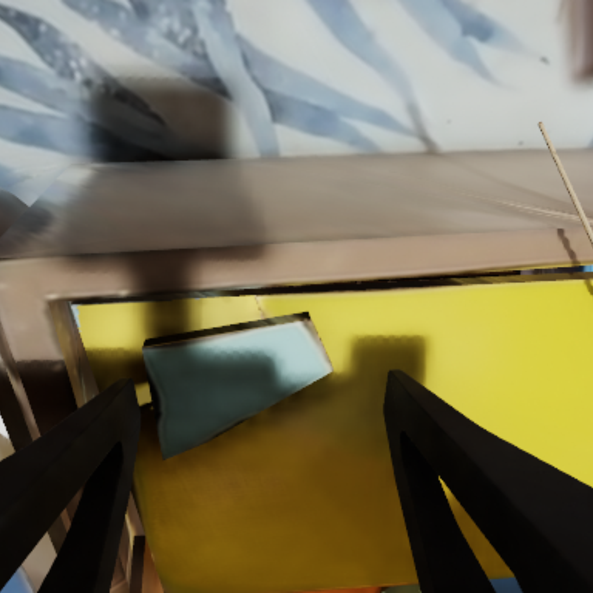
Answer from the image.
lateral delta fingertips to the pale blue tile shard at (274, 363)
Answer in millimetres. Just the number. Use signs: + is right.
Answer: +3
What's the along-axis gap between the gripper tips and the point at (511, 198), in millimetres? Just the number.
Answer: 37
Which gripper-frame move puts the fingers right at the point at (252, 377), in millimetres? Just the number. Positive means right and down and forward.
Answer: (-3, -1, +5)
Determine the lateral and vertical displacement of the end effector required to align it with the point at (221, 331) in the gripper's own frame. Answer in millimetres. Just the number. Use signs: + is right and down.
Answer: (-10, -13)
